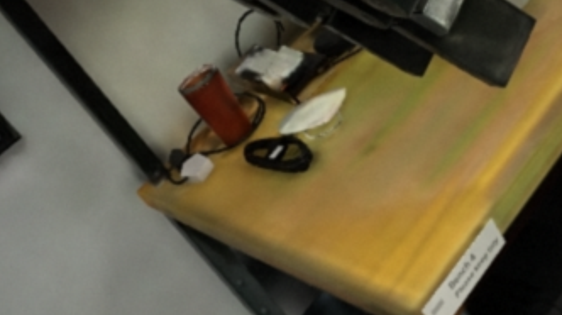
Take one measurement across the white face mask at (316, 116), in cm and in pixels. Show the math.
Real size: about 12.4 cm
Opposite edges: (283, 133), (341, 104)
Size in the image = sqrt((341 - 283)^2 + (133 - 104)^2) = 65 px
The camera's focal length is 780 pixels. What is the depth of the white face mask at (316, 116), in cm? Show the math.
Depth = focal length * real size / size in the image = 780 * 12.4 / 65 = 148.8 cm
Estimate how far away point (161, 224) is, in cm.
175.9
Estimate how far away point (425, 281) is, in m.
1.00
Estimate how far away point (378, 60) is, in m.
1.57
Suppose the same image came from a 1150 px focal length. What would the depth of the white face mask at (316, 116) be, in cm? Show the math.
Depth = focal length * real size / size in the image = 1150 * 12.4 / 65 = 219.4 cm
